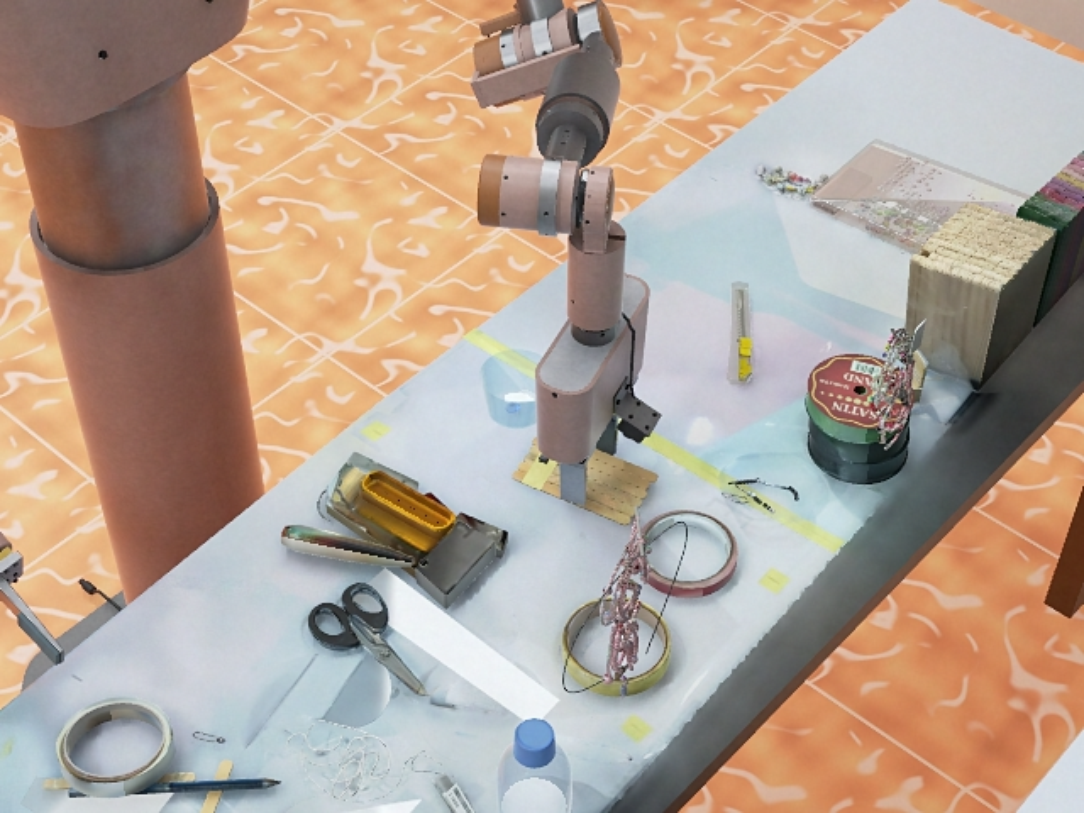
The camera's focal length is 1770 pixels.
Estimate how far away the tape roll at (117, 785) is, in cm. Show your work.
Physical span ~ 8.5 cm
Edges: (57, 759), (174, 735)
Apparent span = sqrt((174 - 57)**2 + (759 - 735)**2) = 119 px
Distance from the camera = focal length * physical span / apparent span = 1770 * 8.5 / 119 = 126.4 cm
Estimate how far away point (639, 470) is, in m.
1.523
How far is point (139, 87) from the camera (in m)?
1.459
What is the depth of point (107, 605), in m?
2.340
